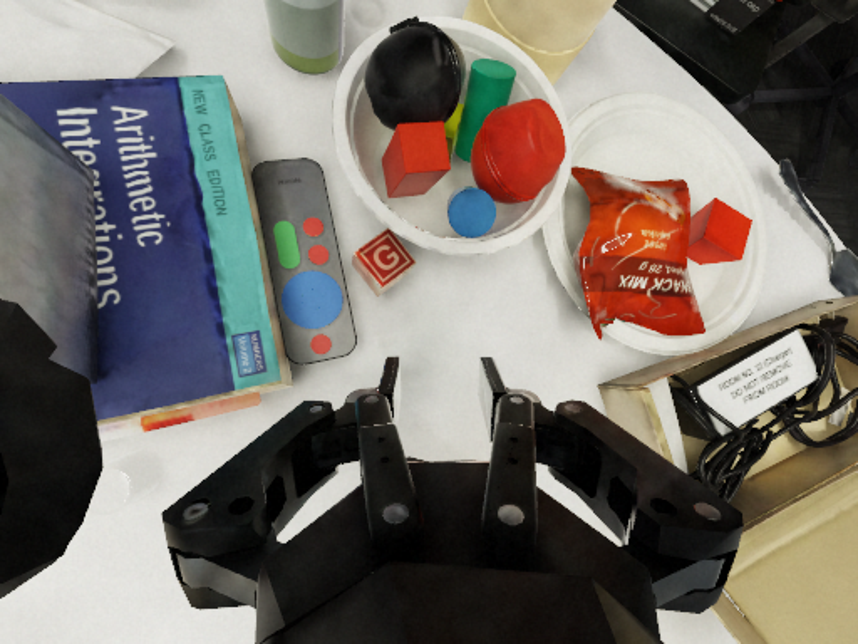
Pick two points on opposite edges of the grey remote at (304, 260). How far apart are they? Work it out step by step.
Real span ~ 13.9 cm
Opposite edges: (284, 159), (324, 360)
Span in pixels = sqrt((324 - 284)**2 + (360 - 159)**2) = 205 px
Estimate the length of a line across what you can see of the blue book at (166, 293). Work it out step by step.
Real span ~ 19.3 cm
Opposite edges: (114, 79), (197, 420)
Span in pixels = sqrt((197 - 114)**2 + (420 - 79)**2) = 351 px
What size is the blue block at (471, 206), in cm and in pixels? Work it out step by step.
Real span ~ 3.0 cm
Opposite edges: (471, 186), (471, 237)
Span in pixels = 237 - 186 = 51 px
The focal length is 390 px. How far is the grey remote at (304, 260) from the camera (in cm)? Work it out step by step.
Distance from the camera = focal length * real span / span in pixels = 390 * 13.9 / 205 = 26.4 cm
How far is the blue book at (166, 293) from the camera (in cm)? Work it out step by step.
Distance from the camera = focal length * real span / span in pixels = 390 * 19.3 / 351 = 21.4 cm
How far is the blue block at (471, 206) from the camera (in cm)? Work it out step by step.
Distance from the camera = focal length * real span / span in pixels = 390 * 3.0 / 51 = 22.9 cm
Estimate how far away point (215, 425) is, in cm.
24.5
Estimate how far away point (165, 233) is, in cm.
21.0
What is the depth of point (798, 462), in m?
0.333
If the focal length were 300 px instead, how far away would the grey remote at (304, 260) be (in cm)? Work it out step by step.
Distance from the camera = focal length * real span / span in pixels = 300 * 13.9 / 205 = 20.3 cm
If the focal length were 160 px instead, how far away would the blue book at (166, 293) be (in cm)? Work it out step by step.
Distance from the camera = focal length * real span / span in pixels = 160 * 19.3 / 351 = 8.8 cm
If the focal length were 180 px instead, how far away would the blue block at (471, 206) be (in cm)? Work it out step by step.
Distance from the camera = focal length * real span / span in pixels = 180 * 3.0 / 51 = 10.6 cm
